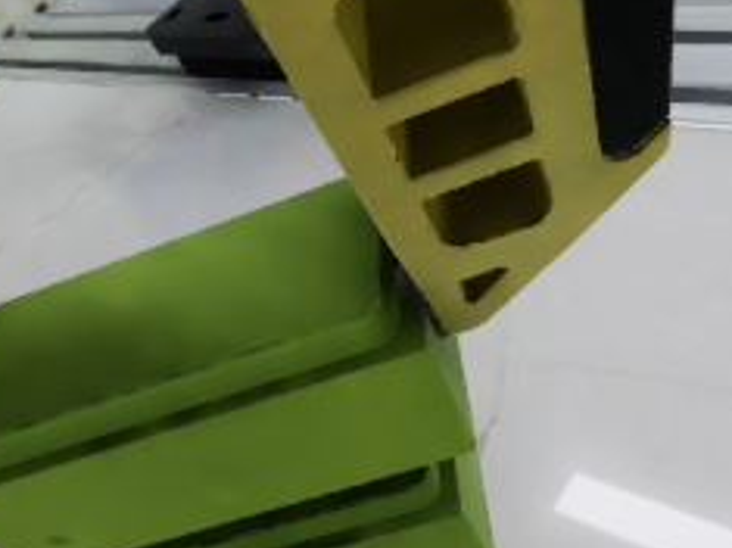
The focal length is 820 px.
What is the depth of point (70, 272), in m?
0.308
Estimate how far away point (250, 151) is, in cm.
32.0
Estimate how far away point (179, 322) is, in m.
0.095
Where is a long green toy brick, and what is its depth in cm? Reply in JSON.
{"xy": [297, 409], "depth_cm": 9.0}
